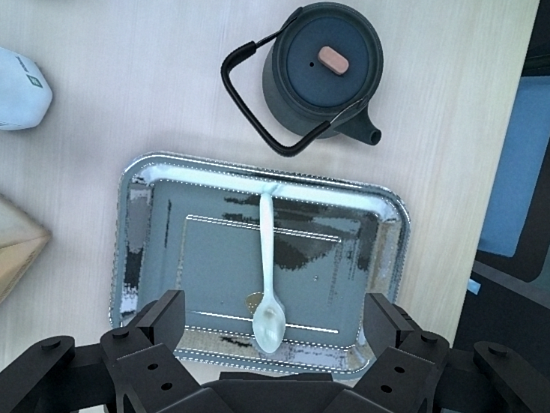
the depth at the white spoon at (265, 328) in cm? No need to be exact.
about 29 cm
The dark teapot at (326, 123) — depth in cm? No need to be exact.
about 21 cm
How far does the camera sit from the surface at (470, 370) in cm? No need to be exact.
about 9 cm
